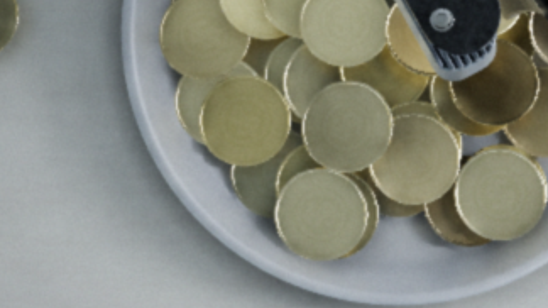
* **the gold coin at <542, 137> camera distance:** 79.6 centimeters
* **the point at <509, 55> distance to camera:** 79.7 centimeters
* **dist the gold coin at <542, 137> to the point at <423, 31>:** 19.6 centimeters
* **3D dist the point at <12, 205> to the point at <16, 188>:** 0.6 centimeters
* **measured depth of the point at <241, 263>:** 79.5 centimeters
* **straight-line distance the point at <241, 263> to the point at <509, 55>:** 12.5 centimeters
* **additional distance the point at <306, 178> beyond the point at <423, 31>:** 17.8 centimeters
* **distance camera to the point at <16, 188>:** 80.0 centimeters
